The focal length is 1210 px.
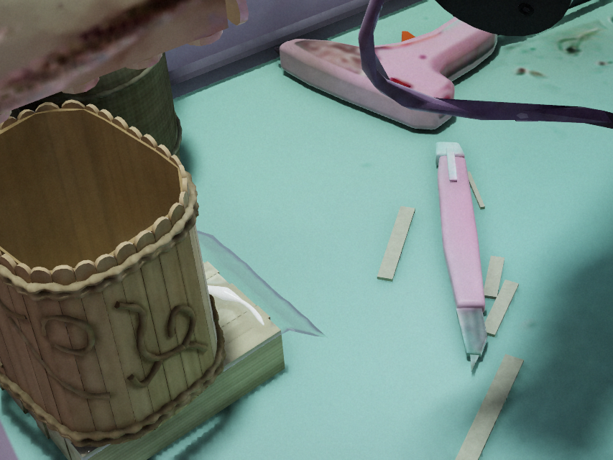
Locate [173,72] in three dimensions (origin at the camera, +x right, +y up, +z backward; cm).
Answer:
(-8.4, 10.0, -77.0)

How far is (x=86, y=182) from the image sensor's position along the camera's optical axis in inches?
22.78

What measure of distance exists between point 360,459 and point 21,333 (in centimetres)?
17.0

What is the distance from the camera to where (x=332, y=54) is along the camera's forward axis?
0.76 metres

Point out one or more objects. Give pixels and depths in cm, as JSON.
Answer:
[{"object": "pink craft knife", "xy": [455, 201], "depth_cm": 67.7}, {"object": "short cut stick", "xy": [508, 289], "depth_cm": 63.9}, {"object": "tan popsicle stick basket", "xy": [47, 188], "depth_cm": 57.5}]

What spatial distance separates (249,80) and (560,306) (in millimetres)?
266

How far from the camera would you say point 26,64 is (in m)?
0.25

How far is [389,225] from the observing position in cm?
68.2

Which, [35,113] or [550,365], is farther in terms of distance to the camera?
[550,365]

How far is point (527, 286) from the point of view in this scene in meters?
0.64

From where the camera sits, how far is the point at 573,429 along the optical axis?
57.6cm

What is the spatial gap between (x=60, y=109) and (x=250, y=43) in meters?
0.26

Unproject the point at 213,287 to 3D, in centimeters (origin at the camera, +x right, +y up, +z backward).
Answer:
(-4.7, -2.9, -60.9)

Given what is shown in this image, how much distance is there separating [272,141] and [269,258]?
0.326 feet

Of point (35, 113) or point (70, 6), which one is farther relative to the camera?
point (35, 113)

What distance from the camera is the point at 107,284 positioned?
47.9cm

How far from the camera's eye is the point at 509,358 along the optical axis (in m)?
0.61

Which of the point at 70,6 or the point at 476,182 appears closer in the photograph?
the point at 70,6
